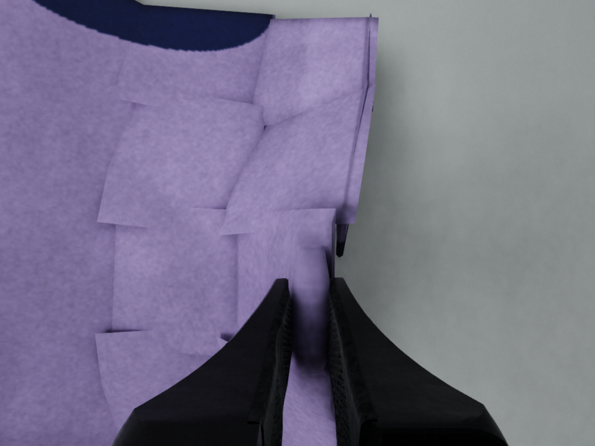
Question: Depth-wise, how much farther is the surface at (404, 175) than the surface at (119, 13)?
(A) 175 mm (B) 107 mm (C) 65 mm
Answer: (C)

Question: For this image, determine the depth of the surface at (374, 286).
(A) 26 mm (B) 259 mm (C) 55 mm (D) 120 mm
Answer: (B)

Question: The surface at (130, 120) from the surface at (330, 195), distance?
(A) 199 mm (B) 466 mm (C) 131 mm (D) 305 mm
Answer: (C)

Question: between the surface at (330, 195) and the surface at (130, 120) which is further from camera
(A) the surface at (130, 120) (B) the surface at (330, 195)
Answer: (A)

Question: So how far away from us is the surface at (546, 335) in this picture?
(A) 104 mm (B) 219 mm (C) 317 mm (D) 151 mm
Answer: (C)

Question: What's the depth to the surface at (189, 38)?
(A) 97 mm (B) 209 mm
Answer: (B)

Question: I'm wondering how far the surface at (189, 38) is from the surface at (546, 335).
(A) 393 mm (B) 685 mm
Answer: (A)

